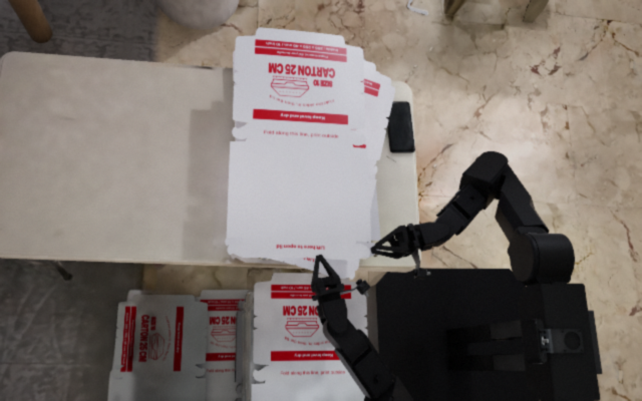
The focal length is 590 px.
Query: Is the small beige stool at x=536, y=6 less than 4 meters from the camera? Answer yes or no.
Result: Yes.
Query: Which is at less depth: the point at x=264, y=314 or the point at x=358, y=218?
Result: The point at x=358, y=218.
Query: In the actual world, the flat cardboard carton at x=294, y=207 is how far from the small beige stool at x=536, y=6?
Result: About 1.99 meters.
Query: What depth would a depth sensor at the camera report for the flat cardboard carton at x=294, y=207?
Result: About 1.50 meters.
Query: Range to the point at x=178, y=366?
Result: About 2.23 meters.
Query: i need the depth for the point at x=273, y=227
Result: About 1.48 meters.
